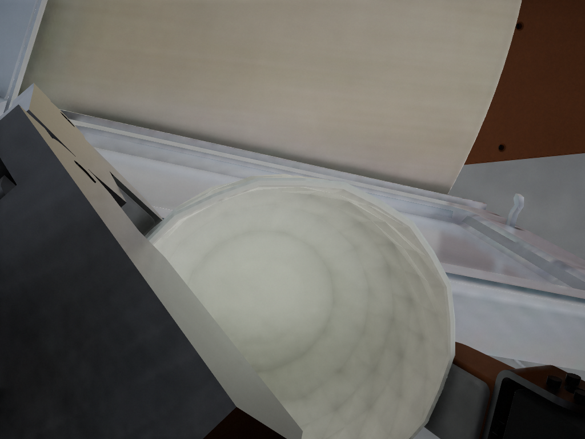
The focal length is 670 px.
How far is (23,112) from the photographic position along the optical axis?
9.9 centimetres

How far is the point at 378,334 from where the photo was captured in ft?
0.72

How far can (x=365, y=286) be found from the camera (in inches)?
8.66

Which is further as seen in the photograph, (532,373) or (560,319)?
(560,319)

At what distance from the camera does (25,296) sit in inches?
3.09

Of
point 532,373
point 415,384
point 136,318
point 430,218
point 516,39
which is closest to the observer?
point 136,318

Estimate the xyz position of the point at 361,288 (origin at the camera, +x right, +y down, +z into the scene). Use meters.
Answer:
(0.023, 0.023, 0.221)

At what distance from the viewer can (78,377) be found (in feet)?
0.23

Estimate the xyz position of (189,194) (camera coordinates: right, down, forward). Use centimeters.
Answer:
(-5.5, -1.4, 36.0)

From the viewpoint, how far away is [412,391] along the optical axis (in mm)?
206

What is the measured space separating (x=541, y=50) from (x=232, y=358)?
3.305 feet

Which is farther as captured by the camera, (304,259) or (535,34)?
(535,34)

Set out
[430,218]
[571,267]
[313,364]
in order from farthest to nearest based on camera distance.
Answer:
[430,218] > [571,267] > [313,364]

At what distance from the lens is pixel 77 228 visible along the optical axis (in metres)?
0.08

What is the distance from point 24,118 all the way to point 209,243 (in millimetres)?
113

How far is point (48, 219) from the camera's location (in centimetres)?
8.4

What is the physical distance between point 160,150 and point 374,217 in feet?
0.91

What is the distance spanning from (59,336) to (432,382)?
14.9 cm

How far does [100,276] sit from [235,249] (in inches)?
5.46

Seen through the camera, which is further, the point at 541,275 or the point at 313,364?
the point at 541,275

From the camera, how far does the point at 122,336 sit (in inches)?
2.74

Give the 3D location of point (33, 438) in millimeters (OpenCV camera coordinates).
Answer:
(-26, 22, 67)

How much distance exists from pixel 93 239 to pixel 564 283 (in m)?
0.33
